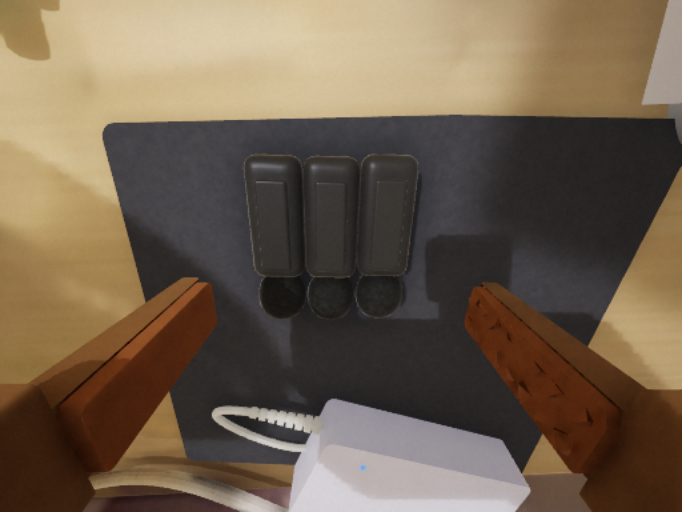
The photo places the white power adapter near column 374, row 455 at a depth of 11 cm.
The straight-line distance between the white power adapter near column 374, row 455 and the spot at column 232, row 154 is 13 cm.
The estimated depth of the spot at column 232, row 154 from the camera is 9 cm.
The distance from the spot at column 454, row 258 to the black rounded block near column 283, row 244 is 7 cm.
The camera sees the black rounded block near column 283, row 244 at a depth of 8 cm.
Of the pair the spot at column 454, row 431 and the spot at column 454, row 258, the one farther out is the spot at column 454, row 431.
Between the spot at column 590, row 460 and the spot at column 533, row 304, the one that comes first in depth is the spot at column 590, row 460.
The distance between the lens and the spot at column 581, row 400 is 4 cm.
